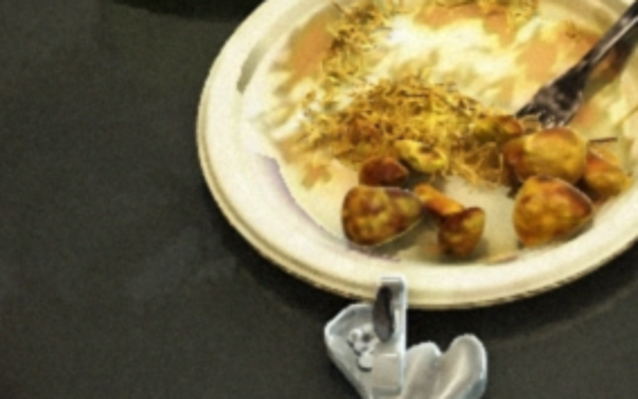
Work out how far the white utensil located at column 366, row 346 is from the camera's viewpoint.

84.2 cm.

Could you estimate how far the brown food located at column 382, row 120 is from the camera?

92.2 cm.

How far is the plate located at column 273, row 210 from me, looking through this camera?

89.2 cm.

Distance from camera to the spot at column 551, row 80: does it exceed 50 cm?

Yes.

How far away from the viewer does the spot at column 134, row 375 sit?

86.1 cm.

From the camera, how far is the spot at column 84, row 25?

100.5 cm.

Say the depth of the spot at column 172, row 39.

99.0 cm.

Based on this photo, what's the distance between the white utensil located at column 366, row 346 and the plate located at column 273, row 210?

8.4 cm.

